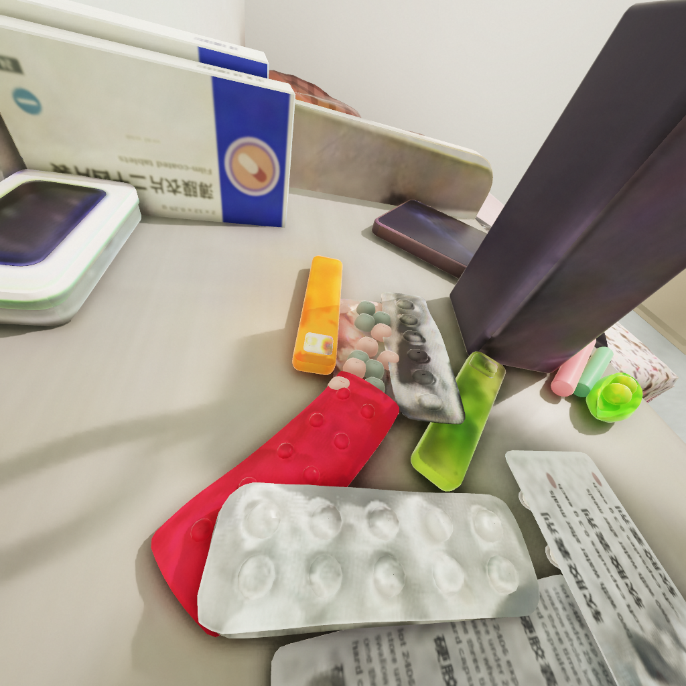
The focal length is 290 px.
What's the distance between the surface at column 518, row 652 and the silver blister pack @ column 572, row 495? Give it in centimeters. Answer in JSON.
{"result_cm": 5.2}
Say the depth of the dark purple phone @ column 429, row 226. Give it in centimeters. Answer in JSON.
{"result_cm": 23.4}
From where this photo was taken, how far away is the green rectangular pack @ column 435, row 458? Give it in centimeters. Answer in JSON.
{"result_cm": 10.2}
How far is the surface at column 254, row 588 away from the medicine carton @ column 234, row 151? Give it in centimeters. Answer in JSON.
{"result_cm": 19.7}
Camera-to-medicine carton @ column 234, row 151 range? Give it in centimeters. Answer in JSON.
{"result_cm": 16.7}
